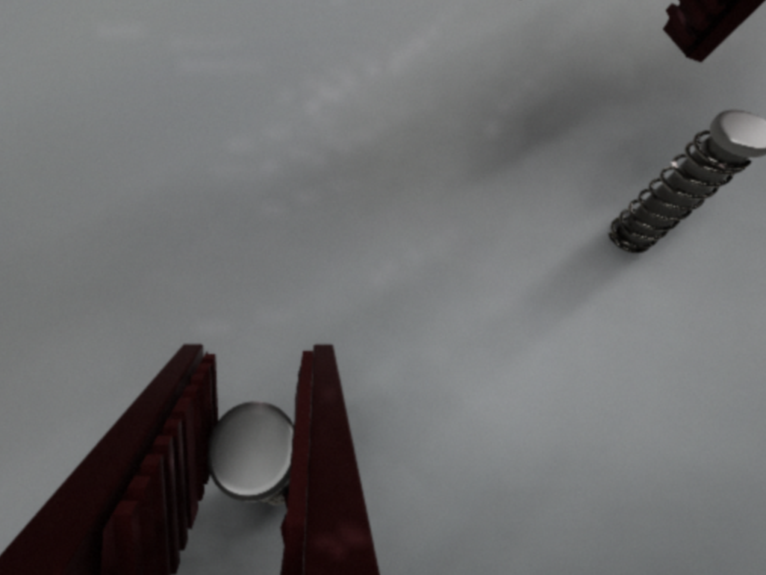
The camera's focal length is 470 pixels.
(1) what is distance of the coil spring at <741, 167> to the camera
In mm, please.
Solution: about 136 mm
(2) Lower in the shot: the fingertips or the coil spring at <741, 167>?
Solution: the fingertips
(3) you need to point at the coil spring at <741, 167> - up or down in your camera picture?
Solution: up
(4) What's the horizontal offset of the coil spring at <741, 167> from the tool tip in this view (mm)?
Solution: 135 mm right
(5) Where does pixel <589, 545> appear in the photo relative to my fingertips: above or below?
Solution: below
